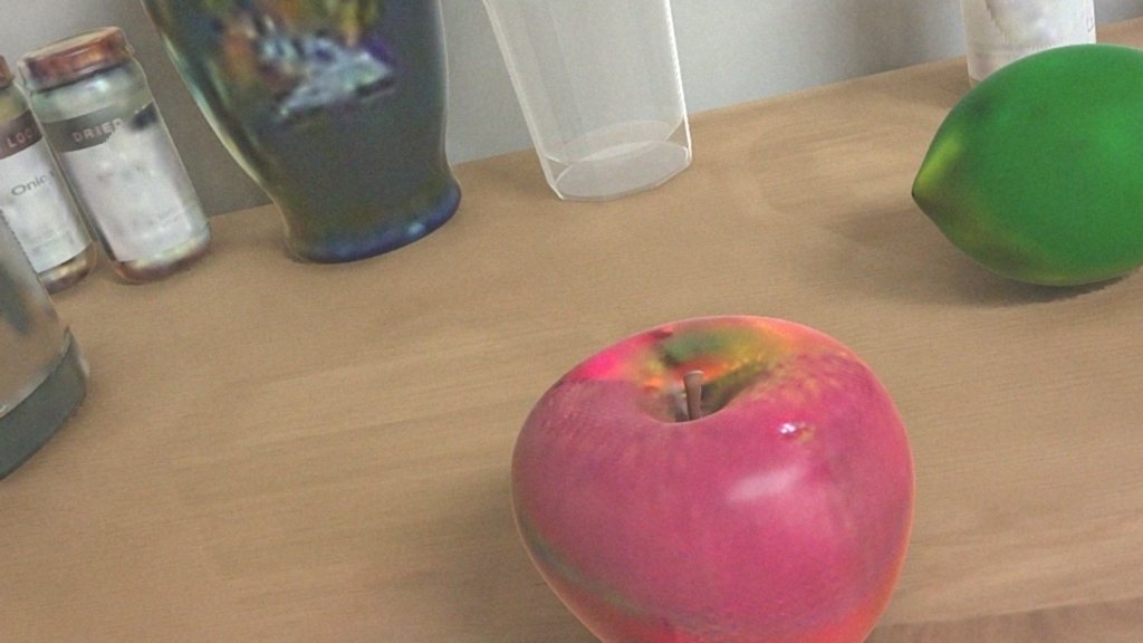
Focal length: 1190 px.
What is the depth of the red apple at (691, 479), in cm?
21.7
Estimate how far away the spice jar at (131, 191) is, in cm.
51.7
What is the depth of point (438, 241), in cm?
51.2
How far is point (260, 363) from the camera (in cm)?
44.8
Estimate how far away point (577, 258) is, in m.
0.460
